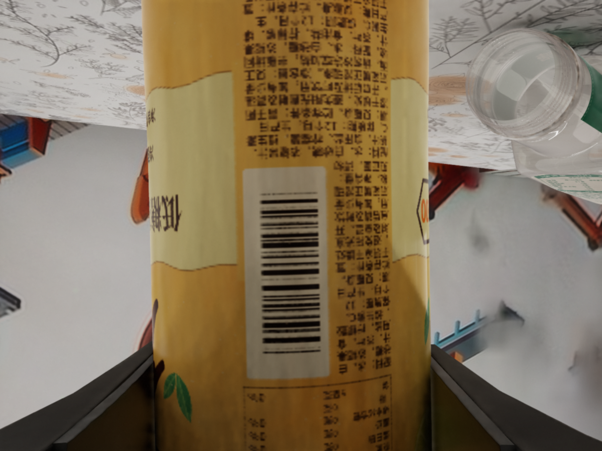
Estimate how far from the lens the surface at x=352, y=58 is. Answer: 10.8 centimetres
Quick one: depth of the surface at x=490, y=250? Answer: 83.3 centimetres
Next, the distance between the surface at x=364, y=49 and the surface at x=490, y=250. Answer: 77.0 centimetres
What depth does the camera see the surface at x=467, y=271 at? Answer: 82.7 centimetres
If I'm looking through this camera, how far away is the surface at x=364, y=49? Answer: 10.9 centimetres
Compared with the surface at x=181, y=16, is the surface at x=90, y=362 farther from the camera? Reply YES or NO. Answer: YES
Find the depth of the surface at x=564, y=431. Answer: 9.0 centimetres
